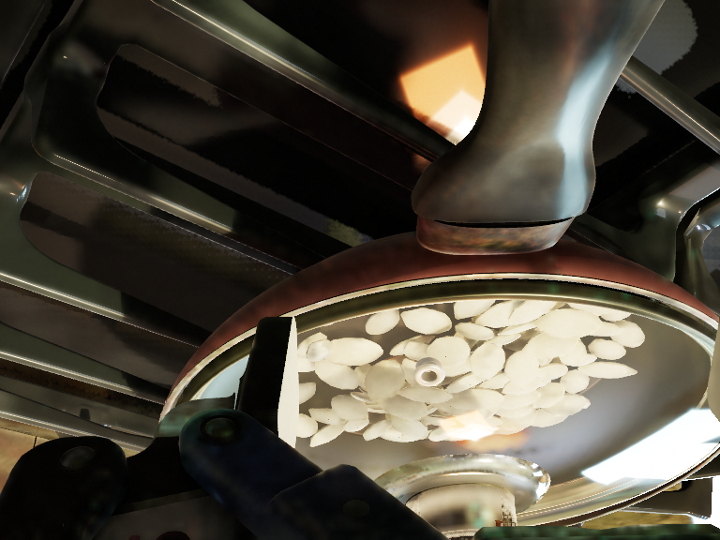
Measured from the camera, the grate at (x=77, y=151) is 22.6cm away.
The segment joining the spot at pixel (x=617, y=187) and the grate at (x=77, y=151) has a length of 20.6cm.
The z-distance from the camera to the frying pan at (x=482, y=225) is 19.4cm.
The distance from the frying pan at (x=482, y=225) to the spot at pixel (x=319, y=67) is 5.8cm.
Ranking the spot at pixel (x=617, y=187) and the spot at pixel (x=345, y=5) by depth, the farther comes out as the spot at pixel (x=617, y=187).
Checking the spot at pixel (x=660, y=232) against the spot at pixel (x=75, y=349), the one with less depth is the spot at pixel (x=660, y=232).
